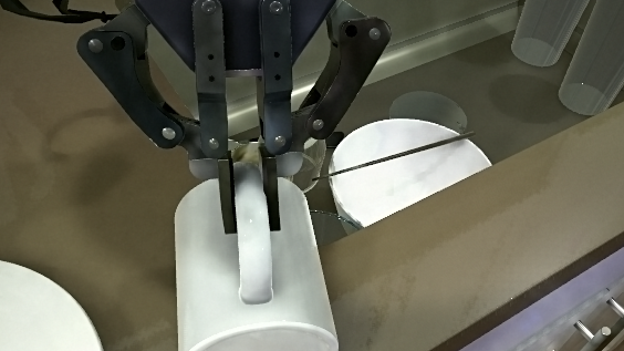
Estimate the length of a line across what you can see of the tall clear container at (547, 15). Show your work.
Actual size ≈ 8.2 cm
Opposite edges: (524, 3), (574, 29)
Apparent size = sqrt((574 - 524)^2 + (29 - 3)^2) = 56 px
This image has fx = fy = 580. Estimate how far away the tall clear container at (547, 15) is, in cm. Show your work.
Depth = focal length * actual size / apparent size = 580 * 8.2 / 56 = 84.9 cm
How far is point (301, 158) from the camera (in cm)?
26.7
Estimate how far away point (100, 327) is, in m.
0.350
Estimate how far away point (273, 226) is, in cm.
27.2
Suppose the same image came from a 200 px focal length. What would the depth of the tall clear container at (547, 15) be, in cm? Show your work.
Depth = focal length * actual size / apparent size = 200 * 8.2 / 56 = 29.3 cm
